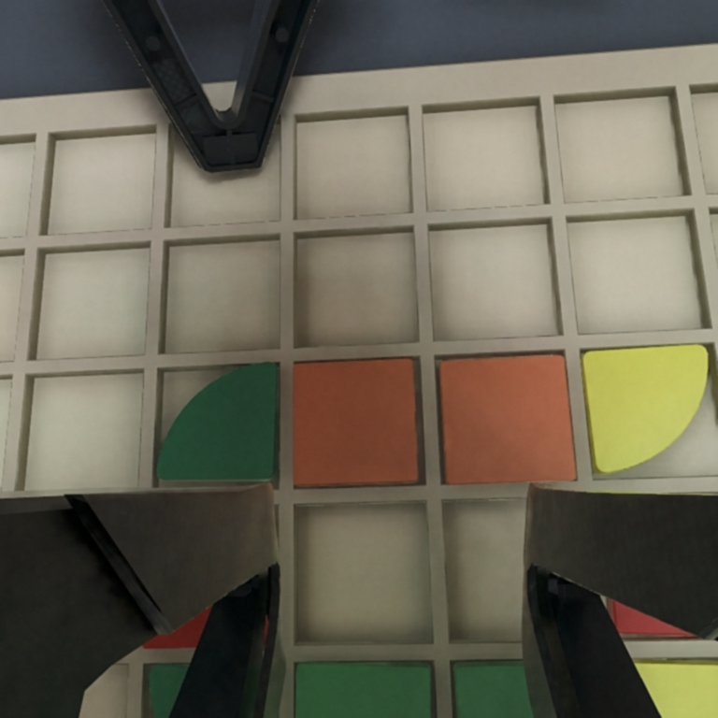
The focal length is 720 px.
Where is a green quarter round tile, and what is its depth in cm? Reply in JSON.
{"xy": [247, 431], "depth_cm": 14.8}
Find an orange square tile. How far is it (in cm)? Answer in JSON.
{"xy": [483, 396], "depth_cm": 14.5}
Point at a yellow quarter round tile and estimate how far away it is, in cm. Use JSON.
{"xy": [632, 405], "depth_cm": 14.2}
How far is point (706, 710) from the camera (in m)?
0.128
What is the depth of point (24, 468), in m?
0.155
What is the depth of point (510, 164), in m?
0.163
